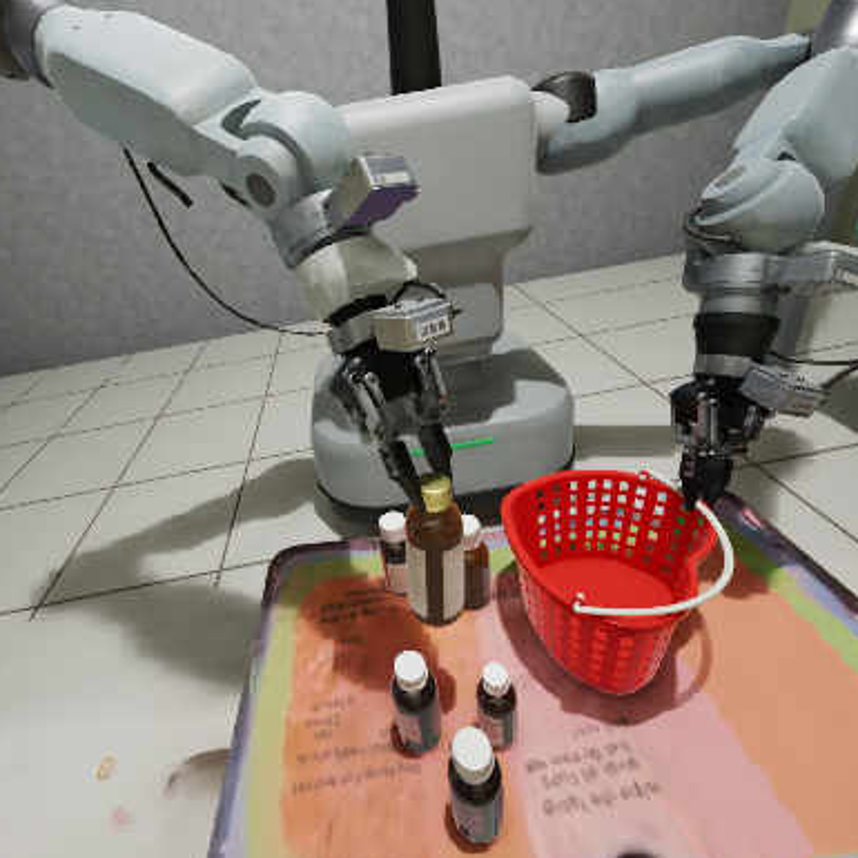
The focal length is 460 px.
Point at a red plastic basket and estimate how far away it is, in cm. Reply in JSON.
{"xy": [578, 600], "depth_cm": 38.5}
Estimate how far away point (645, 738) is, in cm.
40.7
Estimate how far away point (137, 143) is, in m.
0.393
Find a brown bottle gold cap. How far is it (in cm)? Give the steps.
Location: (435, 549)
Edges: (406, 566), (463, 566)
Span in pixels = 463 − 406 = 57 px
Real span ≈ 4.7 cm
Distance = focal length × real span / span in pixels = 460 × 4.7 / 57 = 37.9 cm
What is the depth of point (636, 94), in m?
0.616
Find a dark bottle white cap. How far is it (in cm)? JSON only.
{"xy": [504, 709], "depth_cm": 39.3}
